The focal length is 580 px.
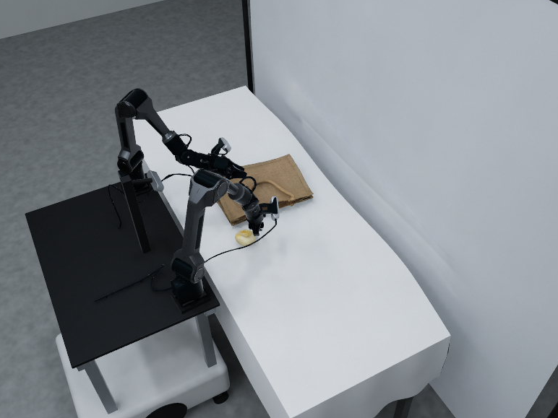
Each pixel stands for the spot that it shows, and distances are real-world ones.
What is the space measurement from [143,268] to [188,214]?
402mm

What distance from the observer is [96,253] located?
205.3cm

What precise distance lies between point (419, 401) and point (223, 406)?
859mm

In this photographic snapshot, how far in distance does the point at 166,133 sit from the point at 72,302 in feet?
2.103

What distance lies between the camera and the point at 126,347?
2.467 meters

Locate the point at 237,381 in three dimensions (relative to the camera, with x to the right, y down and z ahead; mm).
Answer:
(-188, 781, 2613)

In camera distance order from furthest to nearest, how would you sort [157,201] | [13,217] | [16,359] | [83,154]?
[83,154]
[13,217]
[16,359]
[157,201]

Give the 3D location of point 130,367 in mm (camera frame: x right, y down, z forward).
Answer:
(-614, 655, 2401)

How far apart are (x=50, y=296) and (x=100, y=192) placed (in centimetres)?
50.3

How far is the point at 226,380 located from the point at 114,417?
1.531 feet

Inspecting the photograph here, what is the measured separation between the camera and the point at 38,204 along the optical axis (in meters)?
3.468

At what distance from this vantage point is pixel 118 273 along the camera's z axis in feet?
6.513

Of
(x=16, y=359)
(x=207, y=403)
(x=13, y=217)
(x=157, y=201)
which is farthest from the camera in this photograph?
(x=13, y=217)

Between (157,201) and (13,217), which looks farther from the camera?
(13,217)

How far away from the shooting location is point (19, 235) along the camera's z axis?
329.2 cm

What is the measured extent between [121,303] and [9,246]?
1663 mm

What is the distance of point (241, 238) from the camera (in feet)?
7.136

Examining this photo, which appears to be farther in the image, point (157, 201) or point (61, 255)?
point (157, 201)

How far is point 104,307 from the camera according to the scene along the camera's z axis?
1.888 m

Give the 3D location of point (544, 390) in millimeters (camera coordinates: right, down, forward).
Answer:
(1179, 805, 2539)

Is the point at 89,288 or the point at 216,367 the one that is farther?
the point at 216,367

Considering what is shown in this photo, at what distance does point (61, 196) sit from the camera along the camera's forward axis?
351.6 centimetres

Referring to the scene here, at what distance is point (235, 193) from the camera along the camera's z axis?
184.2cm
